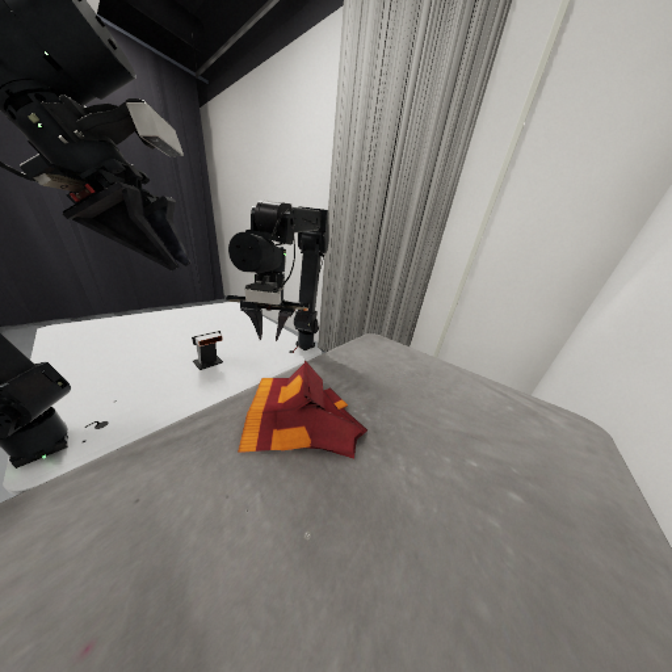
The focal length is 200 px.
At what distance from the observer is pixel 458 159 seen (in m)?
1.104

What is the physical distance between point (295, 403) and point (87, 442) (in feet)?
1.238

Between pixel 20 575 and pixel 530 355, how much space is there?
174.1 cm

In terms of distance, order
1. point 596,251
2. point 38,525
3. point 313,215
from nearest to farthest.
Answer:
1. point 38,525
2. point 313,215
3. point 596,251

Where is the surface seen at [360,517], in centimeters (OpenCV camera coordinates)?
(3.8, 28.3, 31.1)

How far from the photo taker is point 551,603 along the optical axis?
0.826 feet

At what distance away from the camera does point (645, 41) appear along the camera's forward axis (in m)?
0.716

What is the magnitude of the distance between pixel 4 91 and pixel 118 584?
1.612 ft

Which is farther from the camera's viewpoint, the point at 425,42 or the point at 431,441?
the point at 425,42

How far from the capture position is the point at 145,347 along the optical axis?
650 mm

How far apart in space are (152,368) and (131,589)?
48.4 cm

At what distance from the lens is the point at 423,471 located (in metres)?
0.386

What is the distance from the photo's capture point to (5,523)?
0.265 metres

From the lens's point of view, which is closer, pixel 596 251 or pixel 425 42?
pixel 596 251

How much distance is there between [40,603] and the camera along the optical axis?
0.214m

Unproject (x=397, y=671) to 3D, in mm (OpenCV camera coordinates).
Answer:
(61, 337, 200)

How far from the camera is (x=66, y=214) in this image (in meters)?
0.184
